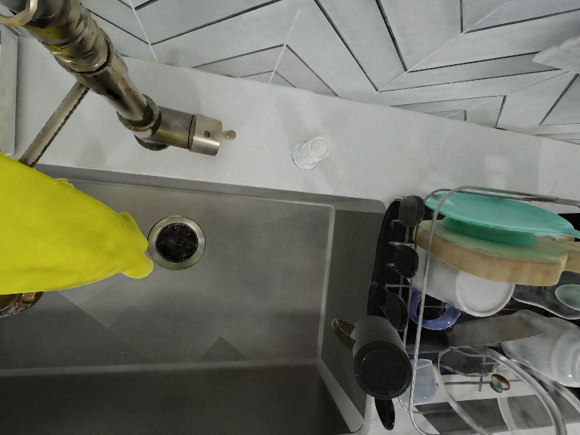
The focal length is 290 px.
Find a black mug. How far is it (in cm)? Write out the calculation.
Pixel: (371, 356)
Edge pixels: (360, 319), (395, 397)
Span in pixels = √((395 − 360)² + (397 − 319)²) = 85 px
Physical span ≈ 10.1 cm
Distance = focal length × physical span ÷ span in pixels = 290 × 10.1 ÷ 85 = 34.5 cm
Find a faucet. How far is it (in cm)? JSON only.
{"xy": [96, 60], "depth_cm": 16.6}
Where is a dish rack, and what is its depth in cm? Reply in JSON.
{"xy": [399, 313], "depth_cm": 33.5}
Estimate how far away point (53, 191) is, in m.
0.20
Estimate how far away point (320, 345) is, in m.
0.71
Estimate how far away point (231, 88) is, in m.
0.41
